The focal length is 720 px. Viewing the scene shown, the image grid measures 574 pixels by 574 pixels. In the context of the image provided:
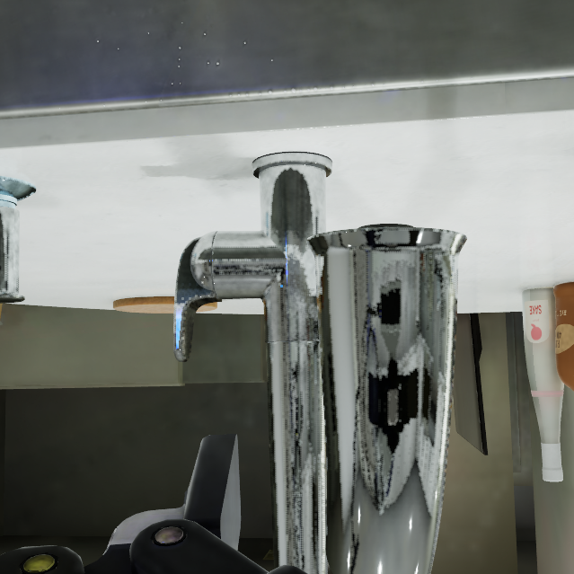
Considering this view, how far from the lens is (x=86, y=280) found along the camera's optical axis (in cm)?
97.8

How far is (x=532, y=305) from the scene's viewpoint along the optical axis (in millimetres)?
1142

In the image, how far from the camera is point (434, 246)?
0.201 m

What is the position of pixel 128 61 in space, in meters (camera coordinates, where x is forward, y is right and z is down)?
(0.409, -0.089, -0.127)

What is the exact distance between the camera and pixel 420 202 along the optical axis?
566 millimetres

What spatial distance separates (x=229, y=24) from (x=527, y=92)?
6.52 inches

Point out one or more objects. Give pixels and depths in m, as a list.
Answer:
- faucet handle [189, 293]: 0.443 m
- round wooden trivet [155, 307]: 1.231 m

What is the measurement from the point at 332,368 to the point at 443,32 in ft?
0.809

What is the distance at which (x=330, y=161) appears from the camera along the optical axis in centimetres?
44.7

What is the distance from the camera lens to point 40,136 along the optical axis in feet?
1.369

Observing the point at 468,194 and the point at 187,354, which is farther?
the point at 468,194

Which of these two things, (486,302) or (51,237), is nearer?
(51,237)

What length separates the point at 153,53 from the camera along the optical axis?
0.407 m

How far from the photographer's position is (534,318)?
3.730ft

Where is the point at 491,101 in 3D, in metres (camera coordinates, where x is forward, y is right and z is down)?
(0.380, 0.108, -0.098)

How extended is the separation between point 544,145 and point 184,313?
0.240 m

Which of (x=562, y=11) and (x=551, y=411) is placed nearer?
(x=562, y=11)

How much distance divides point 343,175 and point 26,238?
0.346 meters
